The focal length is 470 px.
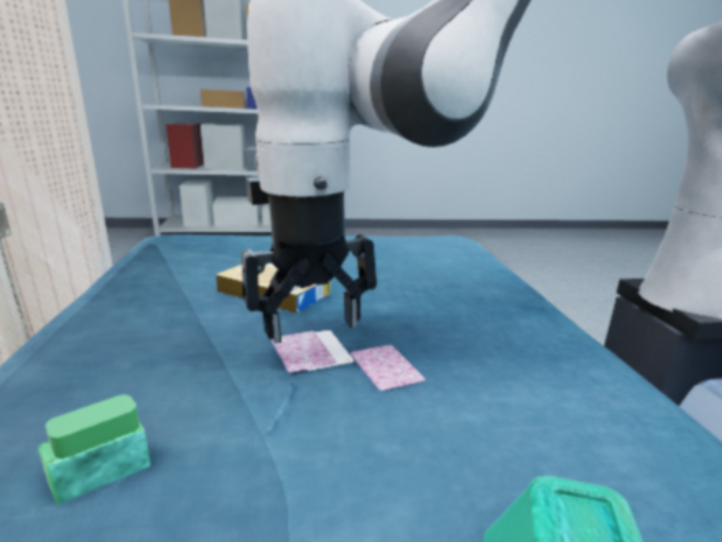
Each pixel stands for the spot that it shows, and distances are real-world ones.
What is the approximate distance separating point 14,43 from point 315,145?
1151mm

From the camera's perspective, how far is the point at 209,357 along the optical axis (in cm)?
54.3

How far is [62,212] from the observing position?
131.6 centimetres

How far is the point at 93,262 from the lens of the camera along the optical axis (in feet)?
4.76

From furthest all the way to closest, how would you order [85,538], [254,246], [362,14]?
[254,246]
[362,14]
[85,538]

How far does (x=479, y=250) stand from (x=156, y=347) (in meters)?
0.67

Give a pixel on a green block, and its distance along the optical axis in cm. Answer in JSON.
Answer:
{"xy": [74, 458], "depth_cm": 33.8}

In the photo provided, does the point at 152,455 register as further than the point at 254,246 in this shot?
No

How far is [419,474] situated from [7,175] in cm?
122.6

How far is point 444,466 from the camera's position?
0.38 meters

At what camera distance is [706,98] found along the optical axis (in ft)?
2.04

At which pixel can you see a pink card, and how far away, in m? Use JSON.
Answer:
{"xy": [299, 348], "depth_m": 0.558}

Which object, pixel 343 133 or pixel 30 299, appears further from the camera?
pixel 30 299

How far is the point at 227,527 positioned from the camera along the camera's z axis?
1.060ft

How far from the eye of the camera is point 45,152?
1256 millimetres

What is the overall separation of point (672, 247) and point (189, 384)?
26.57 inches

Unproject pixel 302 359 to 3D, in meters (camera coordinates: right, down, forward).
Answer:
(-0.067, 0.102, 0.534)

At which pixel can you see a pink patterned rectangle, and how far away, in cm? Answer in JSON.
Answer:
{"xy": [391, 362], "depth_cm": 53.7}

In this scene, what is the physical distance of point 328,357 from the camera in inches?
21.32

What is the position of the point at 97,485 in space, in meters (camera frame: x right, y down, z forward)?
(-0.199, 0.162, 0.354)
